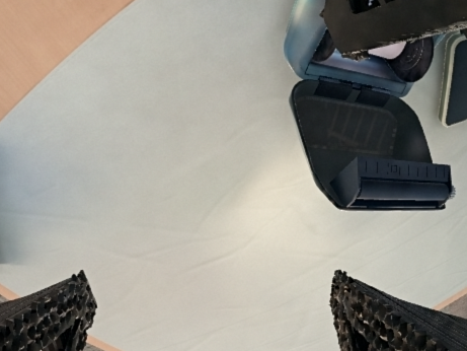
Question: Which one is closer to the fingertips here, pixel 99,62 or pixel 62,234?
Answer: pixel 99,62

